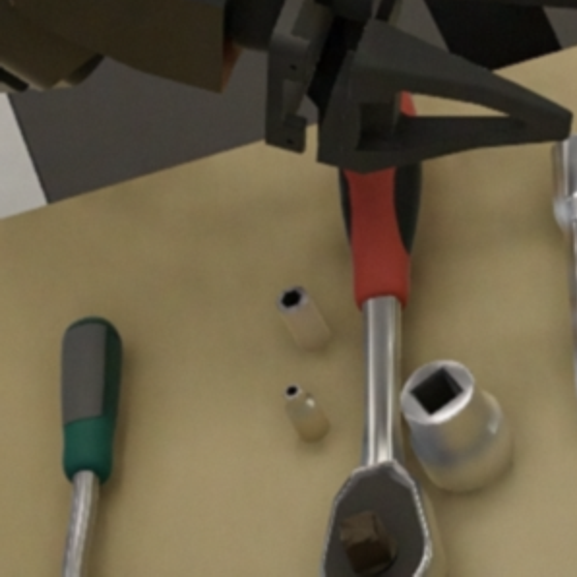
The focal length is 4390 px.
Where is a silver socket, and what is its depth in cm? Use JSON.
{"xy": [450, 411], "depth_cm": 148.0}
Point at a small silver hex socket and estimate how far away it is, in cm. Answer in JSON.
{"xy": [304, 330], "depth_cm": 155.4}
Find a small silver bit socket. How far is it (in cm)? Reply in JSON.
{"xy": [308, 415], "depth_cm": 152.7}
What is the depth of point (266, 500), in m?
1.527
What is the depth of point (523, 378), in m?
1.529
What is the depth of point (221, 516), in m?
1.528
